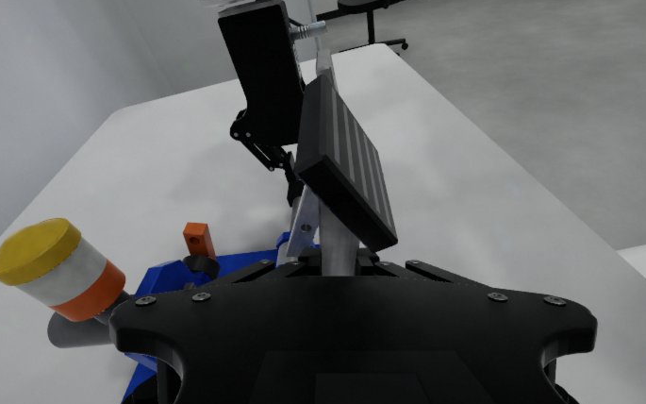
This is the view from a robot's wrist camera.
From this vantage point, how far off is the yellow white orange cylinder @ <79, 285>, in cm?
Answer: 12.0 cm.
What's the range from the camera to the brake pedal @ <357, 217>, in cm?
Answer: 6.6 cm.
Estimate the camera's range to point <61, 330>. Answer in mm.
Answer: 145 mm.
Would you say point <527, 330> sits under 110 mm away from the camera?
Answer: Yes.
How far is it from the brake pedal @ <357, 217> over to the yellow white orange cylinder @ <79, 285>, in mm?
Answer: 125 mm.
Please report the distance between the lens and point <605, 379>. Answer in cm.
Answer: 15.0 cm.
